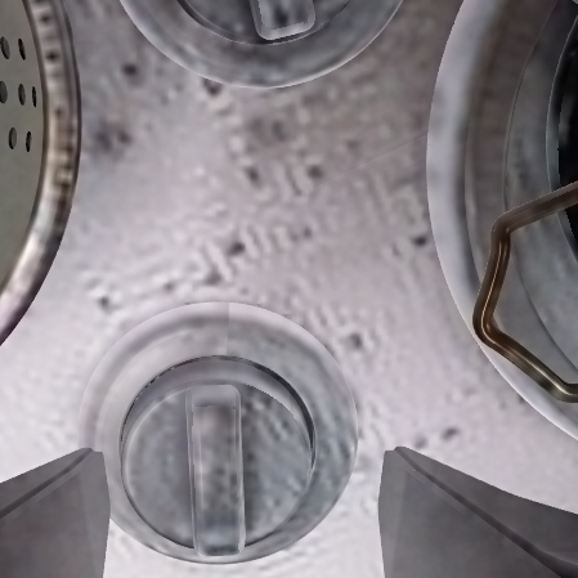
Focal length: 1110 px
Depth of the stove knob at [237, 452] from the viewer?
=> Around 19.7 centimetres
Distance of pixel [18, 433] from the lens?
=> Around 21.5 centimetres
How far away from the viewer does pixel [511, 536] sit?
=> Around 7.9 centimetres
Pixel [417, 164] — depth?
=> Around 20.6 centimetres
